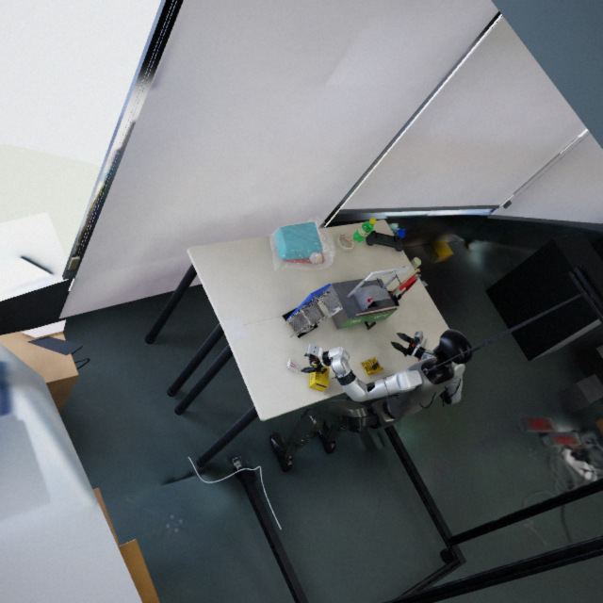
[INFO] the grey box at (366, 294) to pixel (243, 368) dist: 0.66 metres.
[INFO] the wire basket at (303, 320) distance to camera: 2.76 metres.
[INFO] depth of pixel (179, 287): 2.93 metres.
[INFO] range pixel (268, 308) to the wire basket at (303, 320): 0.16 metres.
